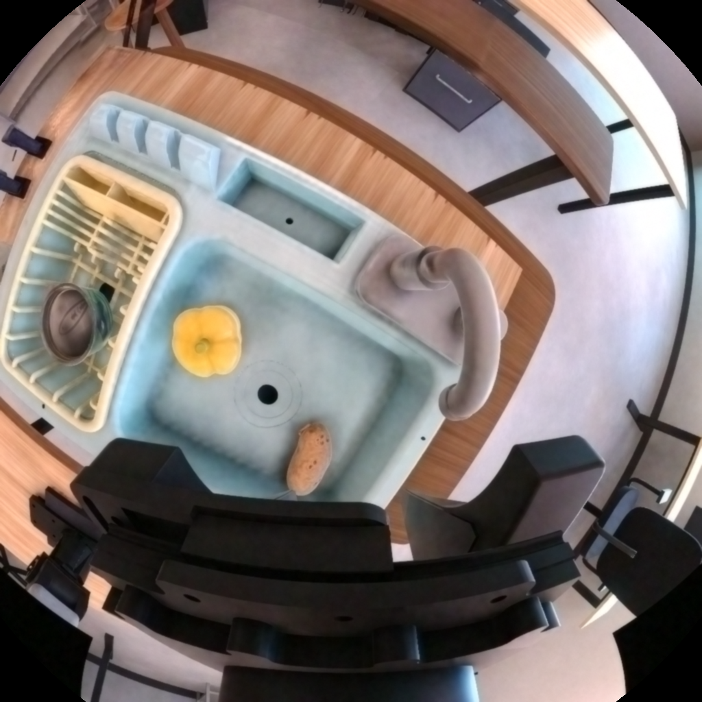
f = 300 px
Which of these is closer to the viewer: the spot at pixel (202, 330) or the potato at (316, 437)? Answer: the spot at pixel (202, 330)
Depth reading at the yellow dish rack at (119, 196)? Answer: around 155 mm
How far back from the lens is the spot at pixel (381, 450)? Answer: around 246 mm
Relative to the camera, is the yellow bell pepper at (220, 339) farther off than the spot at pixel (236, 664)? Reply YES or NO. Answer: YES
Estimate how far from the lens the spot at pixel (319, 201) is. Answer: around 193 mm
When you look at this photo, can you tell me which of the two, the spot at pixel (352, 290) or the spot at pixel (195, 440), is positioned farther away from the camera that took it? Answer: the spot at pixel (195, 440)
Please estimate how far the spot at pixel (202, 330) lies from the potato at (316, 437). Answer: around 122 mm
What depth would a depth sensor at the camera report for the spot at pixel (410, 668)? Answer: around 28 mm
